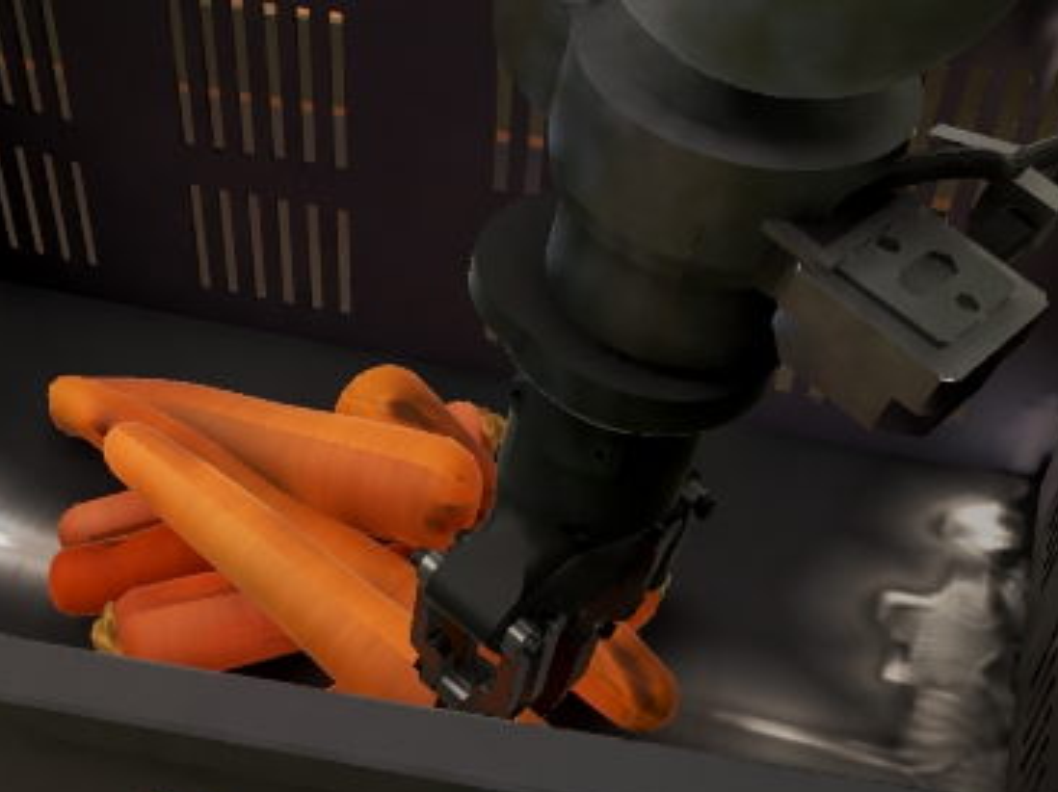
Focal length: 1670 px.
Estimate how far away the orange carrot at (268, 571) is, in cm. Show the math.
Actual span ≈ 2.9 cm
Endpoints: (247, 595), (303, 535)
Span in pixels = √((303 - 247)² + (595 - 535)²) = 82 px
Depth = focal length · actual span / span in pixels = 1670 · 2.9 / 82 = 59.1 cm
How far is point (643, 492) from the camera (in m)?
0.42
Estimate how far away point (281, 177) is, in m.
0.71
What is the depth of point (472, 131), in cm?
66.2
